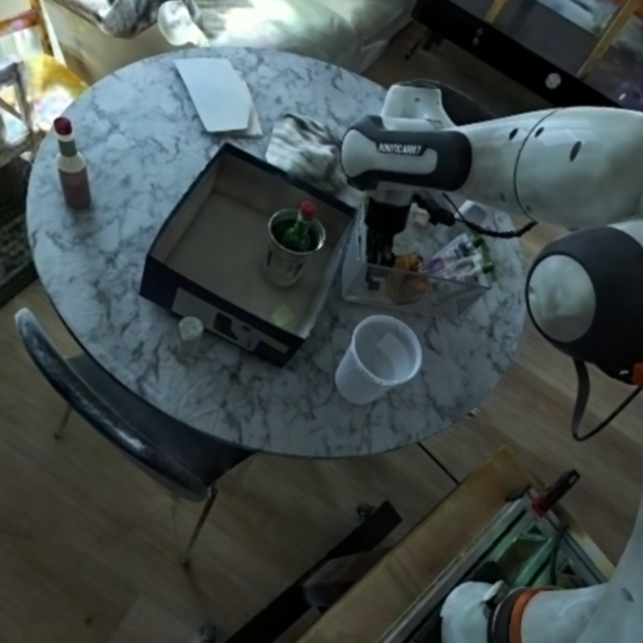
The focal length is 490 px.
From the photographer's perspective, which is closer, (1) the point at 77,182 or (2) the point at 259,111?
(1) the point at 77,182

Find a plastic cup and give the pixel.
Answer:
(390, 364)

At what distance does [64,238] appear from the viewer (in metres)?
0.84

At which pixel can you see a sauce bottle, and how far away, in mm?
(76, 183), 822 mm

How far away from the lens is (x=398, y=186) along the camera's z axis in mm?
696

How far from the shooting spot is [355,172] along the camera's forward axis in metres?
0.67

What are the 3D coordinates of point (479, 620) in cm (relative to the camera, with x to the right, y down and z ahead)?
(20.5, 38.7, 63.4)

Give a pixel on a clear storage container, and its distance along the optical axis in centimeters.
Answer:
(363, 278), 88.0 centimeters

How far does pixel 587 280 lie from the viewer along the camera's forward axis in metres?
0.35

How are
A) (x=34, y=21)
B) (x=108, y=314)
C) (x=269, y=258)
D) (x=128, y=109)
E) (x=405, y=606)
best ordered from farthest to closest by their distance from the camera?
1. (x=34, y=21)
2. (x=128, y=109)
3. (x=269, y=258)
4. (x=108, y=314)
5. (x=405, y=606)

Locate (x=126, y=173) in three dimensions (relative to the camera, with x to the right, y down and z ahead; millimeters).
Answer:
(-377, -286, 947)

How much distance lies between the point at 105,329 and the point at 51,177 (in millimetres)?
330

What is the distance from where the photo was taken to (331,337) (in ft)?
2.96

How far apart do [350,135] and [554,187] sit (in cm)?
31.6

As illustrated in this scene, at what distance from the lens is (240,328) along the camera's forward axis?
775mm

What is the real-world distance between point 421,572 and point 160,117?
39.59 inches

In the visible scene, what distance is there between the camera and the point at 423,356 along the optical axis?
941mm

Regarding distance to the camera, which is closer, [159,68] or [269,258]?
[269,258]

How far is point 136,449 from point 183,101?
78.6cm

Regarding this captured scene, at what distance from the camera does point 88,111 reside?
3.260 feet
